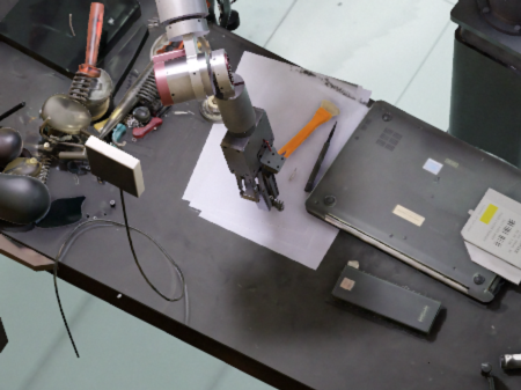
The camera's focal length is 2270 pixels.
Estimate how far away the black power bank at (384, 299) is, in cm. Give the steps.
Physical span ≈ 16.8 cm
Edge pixels: (337, 281), (435, 320)
Span in the image = √((435 - 337)² + (320 - 281)²) = 105 px
Depth = focal length × physical span / span in the image = 2270 × 16.8 / 105 = 363.2 cm
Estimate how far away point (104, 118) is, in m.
3.76
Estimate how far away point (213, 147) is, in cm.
373.6
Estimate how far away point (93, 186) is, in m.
3.70
